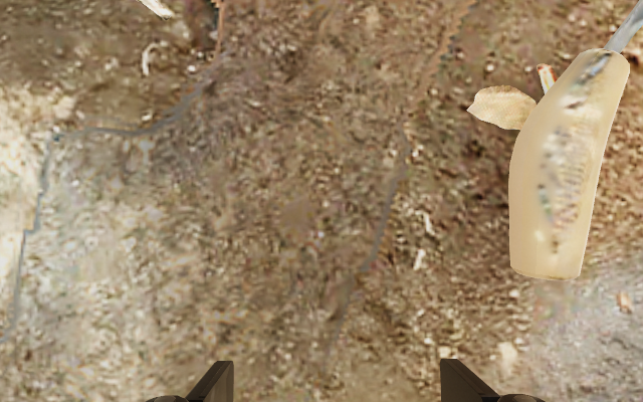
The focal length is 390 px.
[INFO] the wood shaving located at [505, 112] distance from viewpoint: 25.1 centimetres.
[INFO] depth diff the point at [491, 88] - the point at [611, 72]: 3.5 centimetres.
[INFO] depth of the point at [559, 211]: 21.2 centimetres.
[INFO] the sickle located at [592, 89] camera distance: 21.3 centimetres.
